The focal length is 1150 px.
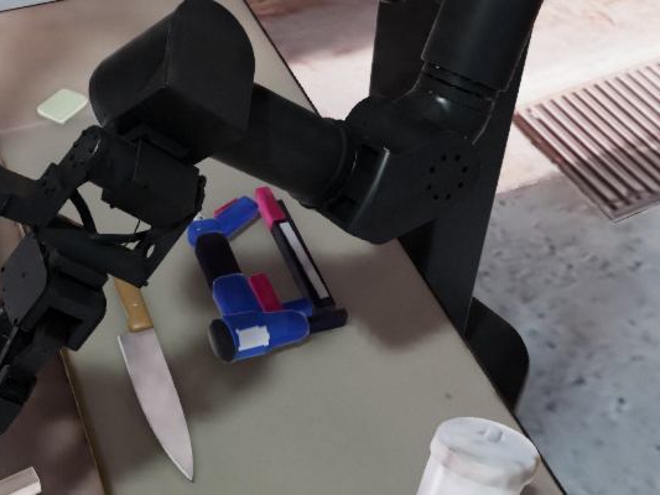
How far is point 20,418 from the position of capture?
1.064 meters

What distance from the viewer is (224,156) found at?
927mm

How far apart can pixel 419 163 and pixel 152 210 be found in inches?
9.72

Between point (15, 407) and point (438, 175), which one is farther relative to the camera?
point (438, 175)

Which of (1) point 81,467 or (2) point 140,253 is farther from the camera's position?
(1) point 81,467

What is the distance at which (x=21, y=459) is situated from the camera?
103.4cm

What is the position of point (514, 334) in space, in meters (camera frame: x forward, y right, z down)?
(2.082, 0.334, 0.158)

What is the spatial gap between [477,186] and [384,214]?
0.723m

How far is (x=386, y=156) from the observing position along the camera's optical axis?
963 millimetres

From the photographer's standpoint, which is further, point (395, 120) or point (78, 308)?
point (395, 120)

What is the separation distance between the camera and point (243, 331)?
1161mm

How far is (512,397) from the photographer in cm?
198.7

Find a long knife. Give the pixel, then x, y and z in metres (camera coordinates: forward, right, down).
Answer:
[162,416], at (1.126, -0.163, 0.165)

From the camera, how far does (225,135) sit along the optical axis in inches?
33.12

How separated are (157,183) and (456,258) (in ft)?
3.265

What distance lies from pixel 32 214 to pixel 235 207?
504 mm

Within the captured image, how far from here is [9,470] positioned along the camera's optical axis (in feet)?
3.364

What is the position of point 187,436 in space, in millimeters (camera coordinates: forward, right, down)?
(1112, -138, 182)

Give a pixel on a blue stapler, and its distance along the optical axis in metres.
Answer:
[263,331], 1.169 metres
